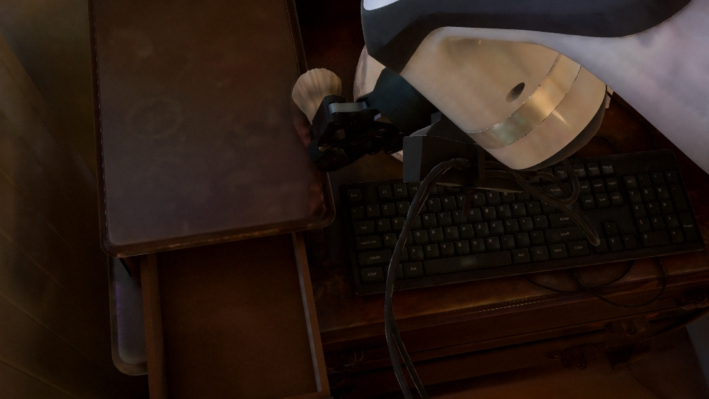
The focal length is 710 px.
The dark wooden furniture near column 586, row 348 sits 143.6 centimeters from the camera.
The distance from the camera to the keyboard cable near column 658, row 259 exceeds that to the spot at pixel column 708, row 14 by 62.4 centimeters.
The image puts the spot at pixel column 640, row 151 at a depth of 96.7 centimeters.
